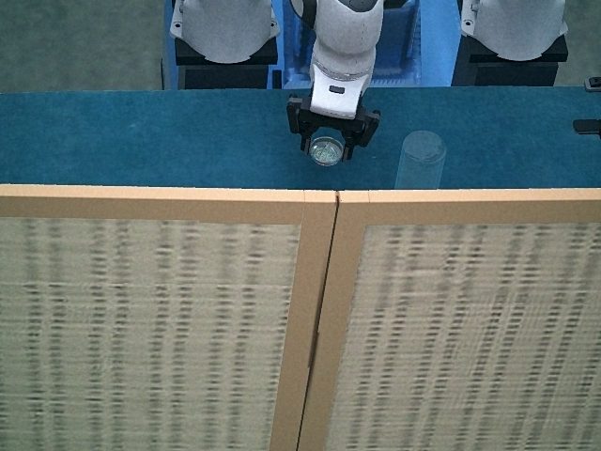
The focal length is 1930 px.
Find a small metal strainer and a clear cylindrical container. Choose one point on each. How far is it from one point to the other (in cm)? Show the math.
Small metal strainer: pixel (323, 156), depth: about 285.7 cm
Clear cylindrical container: pixel (413, 170), depth: about 290.1 cm
Gap across the image: about 13.8 cm
Depth gap = 290.1 - 285.7 = 4.4 cm
Straight-line distance = sqrt(gap across the image^2 + depth gap^2) = sqrt(13.8^2 + 4.4^2) = 14.5 cm
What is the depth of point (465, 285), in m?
1.950
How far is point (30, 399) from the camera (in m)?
2.060
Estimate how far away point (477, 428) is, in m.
2.167
